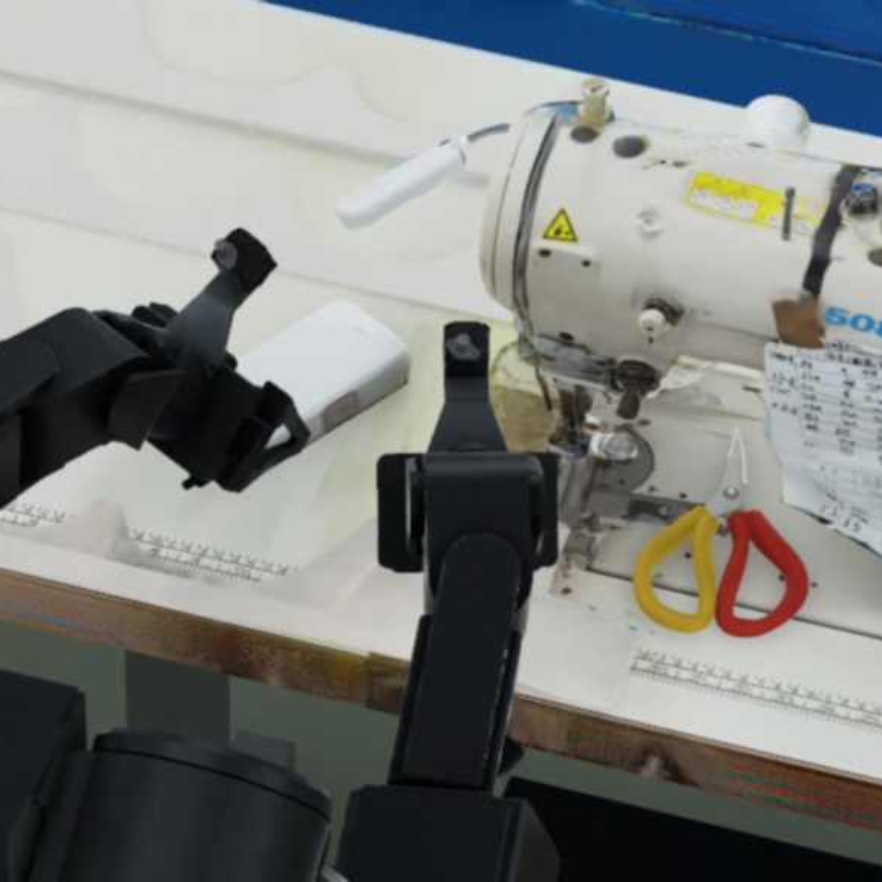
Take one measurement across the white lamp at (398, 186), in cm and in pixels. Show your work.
Real span ~ 8.6 cm
Opposite edges: (341, 223), (459, 147)
Span in pixels = sqrt((459 - 341)**2 + (223 - 147)**2) = 140 px
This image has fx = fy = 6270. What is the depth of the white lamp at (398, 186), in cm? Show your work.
Depth = focal length * real span / span in pixels = 6270 * 8.6 / 140 = 385.2 cm
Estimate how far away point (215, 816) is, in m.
2.945
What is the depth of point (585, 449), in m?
3.776
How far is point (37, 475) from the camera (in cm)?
359.4
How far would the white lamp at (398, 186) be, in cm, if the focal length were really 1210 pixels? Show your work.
Depth = focal length * real span / span in pixels = 1210 * 8.6 / 140 = 74.3 cm
